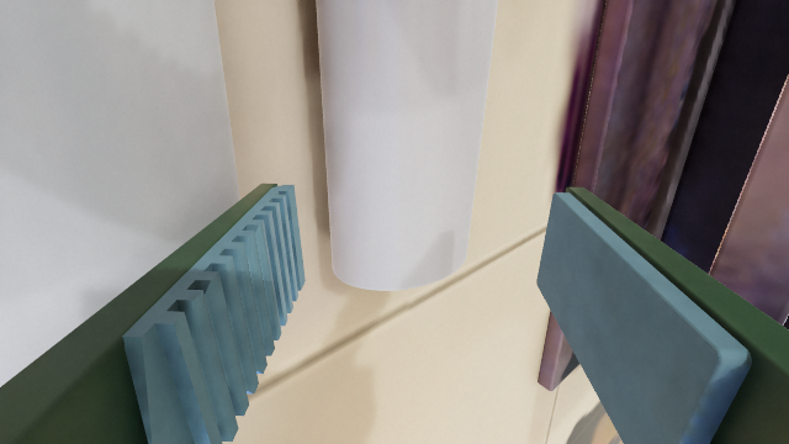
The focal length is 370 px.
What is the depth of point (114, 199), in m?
0.060
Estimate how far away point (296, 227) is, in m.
0.080
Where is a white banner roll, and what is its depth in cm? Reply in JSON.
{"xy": [384, 102], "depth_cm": 9.6}
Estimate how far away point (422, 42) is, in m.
0.092
